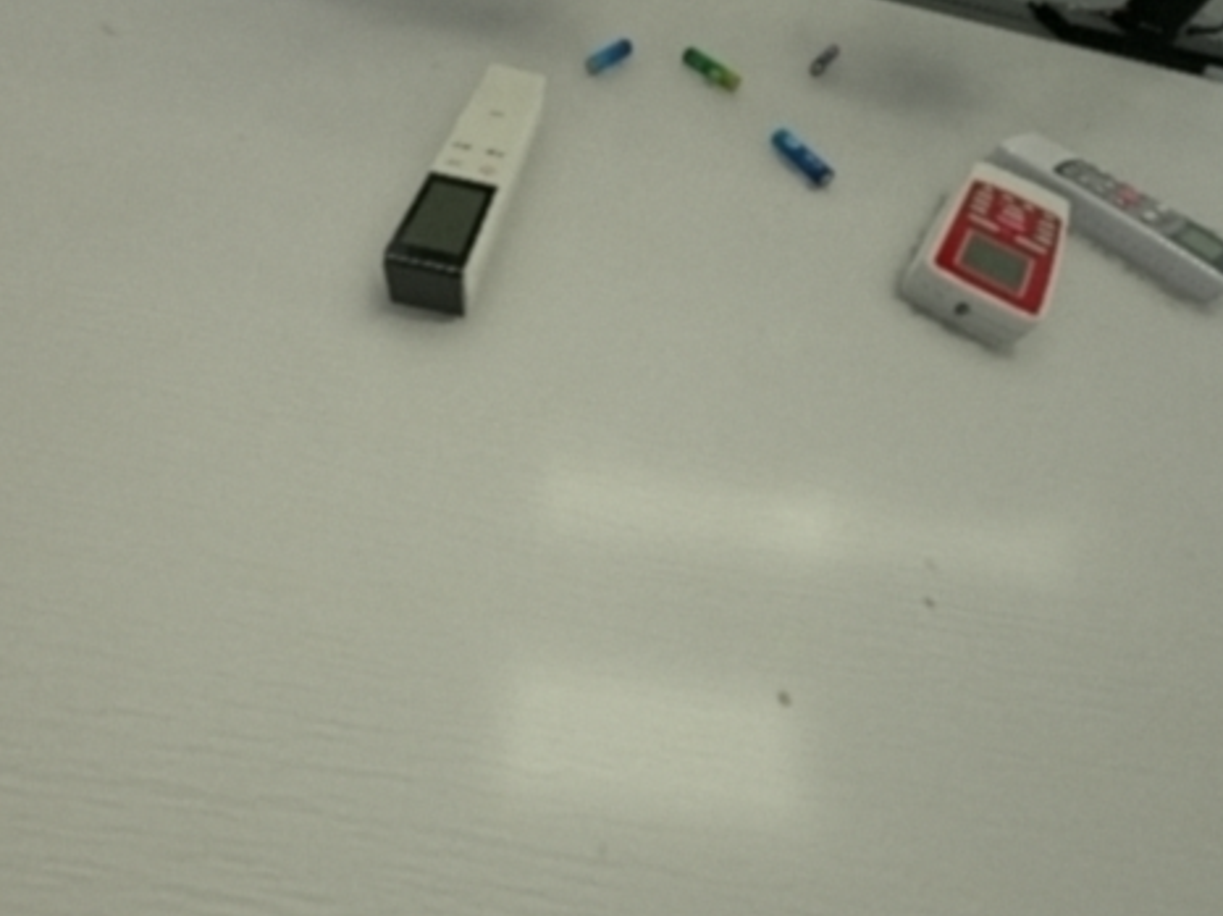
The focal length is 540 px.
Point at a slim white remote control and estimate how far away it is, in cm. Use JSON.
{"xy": [429, 229], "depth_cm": 17.8}
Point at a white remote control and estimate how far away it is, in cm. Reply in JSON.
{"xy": [1006, 269], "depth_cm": 22.8}
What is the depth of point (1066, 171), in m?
0.302
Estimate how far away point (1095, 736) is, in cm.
13.7
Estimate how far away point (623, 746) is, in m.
0.118
